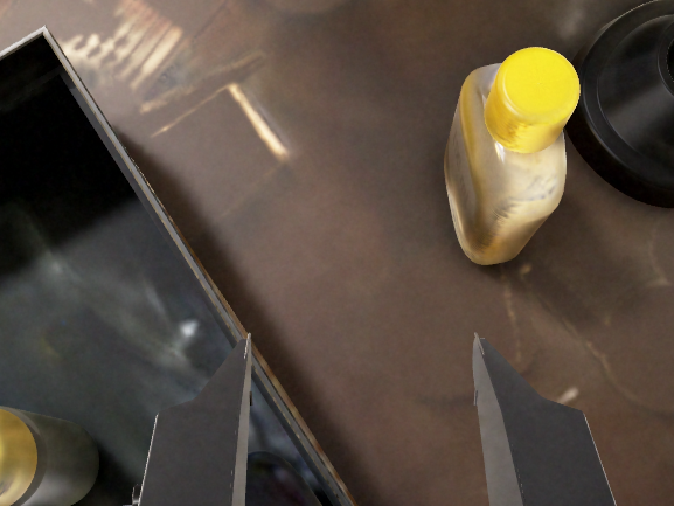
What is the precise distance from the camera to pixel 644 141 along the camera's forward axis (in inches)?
15.61

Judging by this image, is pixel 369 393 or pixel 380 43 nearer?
pixel 369 393

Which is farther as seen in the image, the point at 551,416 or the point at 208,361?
the point at 208,361

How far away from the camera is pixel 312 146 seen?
1.377 ft

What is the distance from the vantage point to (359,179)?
41.7cm

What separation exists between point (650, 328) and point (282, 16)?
0.187 meters

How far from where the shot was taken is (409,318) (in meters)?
0.406

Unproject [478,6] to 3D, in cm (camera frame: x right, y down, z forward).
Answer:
(5.6, -9.8, 43.2)

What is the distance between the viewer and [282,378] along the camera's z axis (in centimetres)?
40.1

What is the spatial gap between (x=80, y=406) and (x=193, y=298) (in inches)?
2.26

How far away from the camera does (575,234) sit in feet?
1.354

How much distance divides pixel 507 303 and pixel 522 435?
0.825 feet

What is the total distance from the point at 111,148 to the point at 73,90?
2.4 cm

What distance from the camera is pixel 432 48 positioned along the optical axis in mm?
428

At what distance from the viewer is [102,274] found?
1.331ft

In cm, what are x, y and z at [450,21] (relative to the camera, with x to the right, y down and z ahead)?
(4.5, -9.2, 43.1)

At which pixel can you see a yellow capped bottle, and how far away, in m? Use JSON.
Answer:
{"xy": [478, 173], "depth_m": 0.332}
